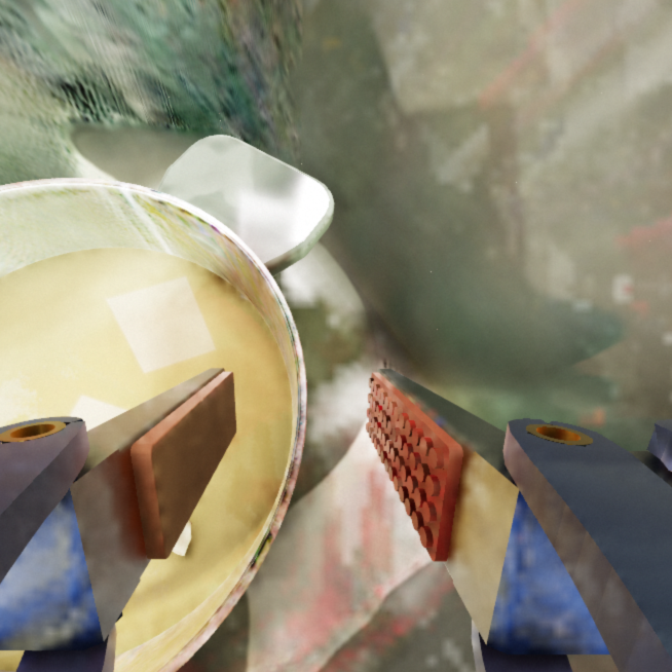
Q: Let me check the distance from pixel <239, 398> to pixel <345, 465>. Answer in centimetres. Format: JSON
A: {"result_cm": 7.3}
Q: How far off is pixel <148, 180> from whoever took this picture (centimetres)? Format: JSON
A: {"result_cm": 21.5}
Q: How far off is pixel <37, 181> from pixel <13, 524> (centimetres)? Format: JSON
A: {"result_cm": 17.6}
Q: Work out which of pixel <37, 181> and pixel <13, 524> is closer to the camera. Format: JSON
A: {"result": "pixel <13, 524>"}
Q: What distance is pixel <334, 600> from the camera at (centimetres)? Format: JSON
A: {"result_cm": 13.0}
Q: Please report the distance between the lens and pixel <345, 465>. Answer in centimetres. Format: JSON
A: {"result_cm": 16.2}
Q: Is pixel <239, 398> more in the foreground than pixel <325, 346>? Format: JSON
A: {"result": true}
